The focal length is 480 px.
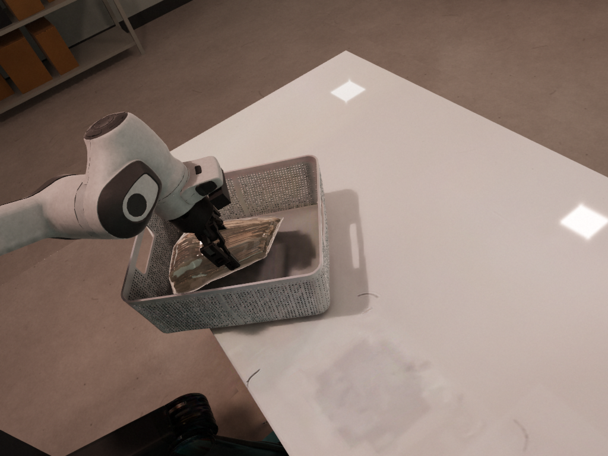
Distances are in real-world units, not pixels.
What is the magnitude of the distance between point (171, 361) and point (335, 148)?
1.070m

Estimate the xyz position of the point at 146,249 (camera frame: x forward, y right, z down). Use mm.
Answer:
(2183, -717, 96)

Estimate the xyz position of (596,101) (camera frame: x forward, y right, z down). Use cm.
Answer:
(214.8, 130.8, -56.4)

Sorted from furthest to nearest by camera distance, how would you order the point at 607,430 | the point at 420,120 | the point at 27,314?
1. the point at 27,314
2. the point at 420,120
3. the point at 607,430

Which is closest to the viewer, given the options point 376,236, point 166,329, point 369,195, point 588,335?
point 588,335

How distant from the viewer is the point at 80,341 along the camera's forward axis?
1917 millimetres

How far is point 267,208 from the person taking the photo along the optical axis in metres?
1.036

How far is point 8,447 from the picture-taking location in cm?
102.8

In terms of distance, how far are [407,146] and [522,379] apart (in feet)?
1.871

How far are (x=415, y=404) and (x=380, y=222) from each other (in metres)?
0.370

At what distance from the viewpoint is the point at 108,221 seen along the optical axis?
2.094 feet

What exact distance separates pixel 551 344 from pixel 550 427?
12.6cm

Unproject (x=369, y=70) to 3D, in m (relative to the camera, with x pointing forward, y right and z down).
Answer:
(1.338, 0.181, -0.438)

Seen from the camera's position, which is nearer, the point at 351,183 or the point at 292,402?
the point at 292,402

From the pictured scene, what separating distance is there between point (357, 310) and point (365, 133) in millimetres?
493

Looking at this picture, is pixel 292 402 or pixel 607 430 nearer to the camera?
pixel 607 430

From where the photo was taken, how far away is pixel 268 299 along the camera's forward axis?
803mm

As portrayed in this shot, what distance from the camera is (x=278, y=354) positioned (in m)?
0.819

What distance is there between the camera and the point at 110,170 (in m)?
0.648

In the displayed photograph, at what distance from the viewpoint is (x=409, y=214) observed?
95.9 centimetres

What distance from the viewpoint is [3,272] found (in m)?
2.304

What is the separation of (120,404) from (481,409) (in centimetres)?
139.4

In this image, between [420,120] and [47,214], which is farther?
[420,120]
